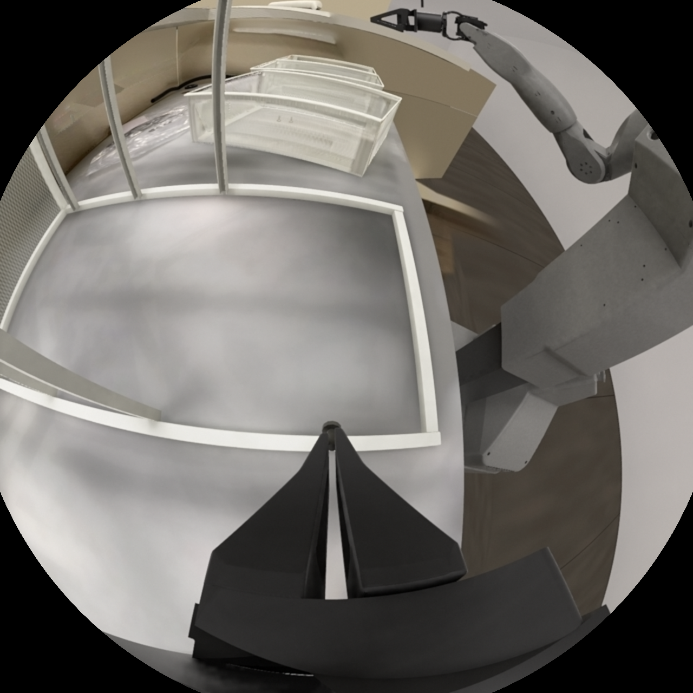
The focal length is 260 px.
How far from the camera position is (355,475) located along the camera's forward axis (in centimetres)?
6.5

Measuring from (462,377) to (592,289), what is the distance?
0.399 m

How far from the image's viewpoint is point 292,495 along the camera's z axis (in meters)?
0.058

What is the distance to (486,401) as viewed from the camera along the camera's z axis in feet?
2.250

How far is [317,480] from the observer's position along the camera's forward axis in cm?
6.6

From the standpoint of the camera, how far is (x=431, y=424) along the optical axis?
20.2 centimetres

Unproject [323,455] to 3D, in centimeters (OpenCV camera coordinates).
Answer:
(-0.8, 3.7, 8.4)

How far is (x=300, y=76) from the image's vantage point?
0.331 metres

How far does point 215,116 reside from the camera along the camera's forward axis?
16.0 cm

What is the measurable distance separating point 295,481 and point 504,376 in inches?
23.04

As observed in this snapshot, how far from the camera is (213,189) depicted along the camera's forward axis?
0.248m

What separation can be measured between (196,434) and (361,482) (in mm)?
148

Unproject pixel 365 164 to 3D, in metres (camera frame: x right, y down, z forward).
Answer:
(0.028, -0.264, 0.311)

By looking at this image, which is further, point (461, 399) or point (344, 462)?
point (461, 399)

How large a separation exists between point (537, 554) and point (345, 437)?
0.075 m

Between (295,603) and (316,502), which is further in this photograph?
(316,502)

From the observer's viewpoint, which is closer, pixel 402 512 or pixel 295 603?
pixel 295 603
